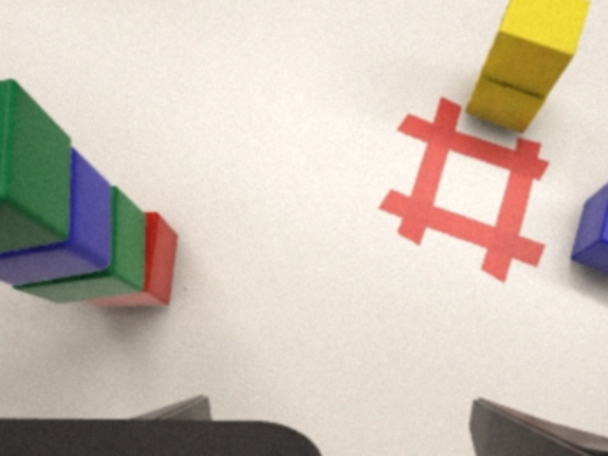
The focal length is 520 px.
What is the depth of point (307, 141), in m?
0.41
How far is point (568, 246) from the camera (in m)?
0.38
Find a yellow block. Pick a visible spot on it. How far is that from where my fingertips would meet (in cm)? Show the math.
Where the fingertips would meet: pixel (341, 409), depth ≈ 14.9 cm
Yellow block: pixel (545, 18), depth ≈ 33.8 cm
Forward = object depth - fingertip depth = 33.8 - 14.9 = 18.9 cm
Right of the fingertips ≈ 13.0 cm
Down from the fingertips ≈ -16.0 cm
Distance = √(forward² + right² + down²) = √(18.9² + 13.0² + (-16.0)²) = 28.0 cm
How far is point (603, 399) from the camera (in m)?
0.33
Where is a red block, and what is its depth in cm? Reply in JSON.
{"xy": [162, 290], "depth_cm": 33.6}
